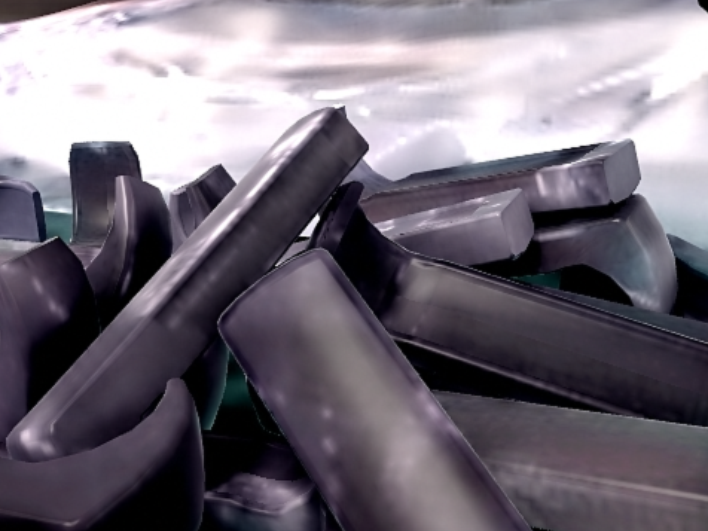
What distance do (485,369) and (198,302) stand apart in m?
0.065

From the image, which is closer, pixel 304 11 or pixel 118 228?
pixel 118 228

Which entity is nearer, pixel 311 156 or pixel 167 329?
pixel 167 329

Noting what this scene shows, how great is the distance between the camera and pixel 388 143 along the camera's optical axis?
330mm

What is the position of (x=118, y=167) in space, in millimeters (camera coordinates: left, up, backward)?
(75, 31, -297)

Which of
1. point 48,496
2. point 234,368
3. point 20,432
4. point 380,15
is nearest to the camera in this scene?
point 48,496

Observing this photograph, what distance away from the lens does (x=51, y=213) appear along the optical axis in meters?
0.349

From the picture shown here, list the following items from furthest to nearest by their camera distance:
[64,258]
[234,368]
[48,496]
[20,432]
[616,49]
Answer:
[616,49] > [234,368] > [64,258] > [20,432] > [48,496]

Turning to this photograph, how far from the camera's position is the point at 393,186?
287 mm

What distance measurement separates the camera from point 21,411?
0.578ft

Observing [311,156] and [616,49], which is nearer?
[311,156]

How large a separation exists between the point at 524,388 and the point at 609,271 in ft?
0.182

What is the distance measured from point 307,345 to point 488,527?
39mm

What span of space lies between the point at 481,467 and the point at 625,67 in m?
0.211

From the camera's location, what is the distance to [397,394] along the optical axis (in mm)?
139

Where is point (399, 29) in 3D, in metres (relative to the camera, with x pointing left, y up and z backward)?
(-0.017, 0.087, -0.348)

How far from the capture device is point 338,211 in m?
0.184

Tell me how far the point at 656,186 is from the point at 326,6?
141mm

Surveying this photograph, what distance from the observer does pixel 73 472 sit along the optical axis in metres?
0.124

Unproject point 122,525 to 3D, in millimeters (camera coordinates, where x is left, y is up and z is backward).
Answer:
(30, -34, -120)

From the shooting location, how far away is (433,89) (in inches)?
13.23

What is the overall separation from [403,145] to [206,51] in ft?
0.296

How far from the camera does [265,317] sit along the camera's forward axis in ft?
0.491
